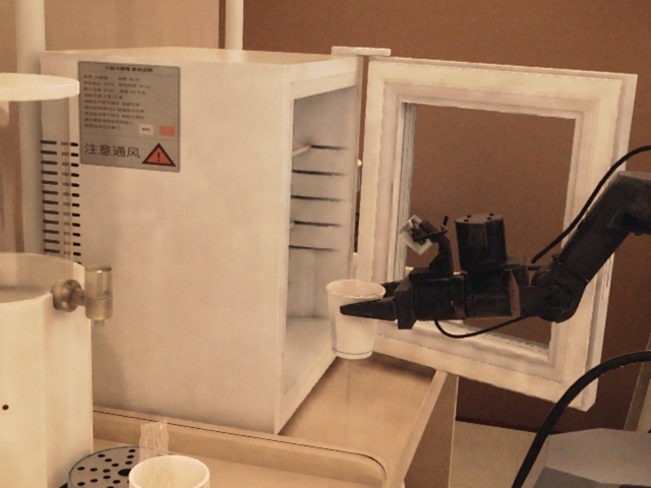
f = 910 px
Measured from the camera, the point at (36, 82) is 0.87 m away.
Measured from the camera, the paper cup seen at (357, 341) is 1.14 m away.
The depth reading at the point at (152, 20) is 1.86 m.
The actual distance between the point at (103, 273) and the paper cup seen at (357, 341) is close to 0.38 m.
